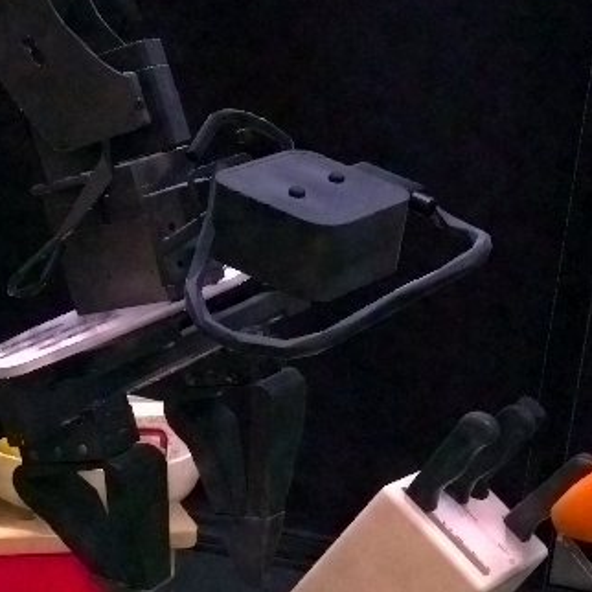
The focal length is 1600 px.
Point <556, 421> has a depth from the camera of 91.8 centimeters.
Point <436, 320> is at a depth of 94.2 centimeters.
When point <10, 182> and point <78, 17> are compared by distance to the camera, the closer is point <78, 17>.
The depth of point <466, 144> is 91.9 centimeters.
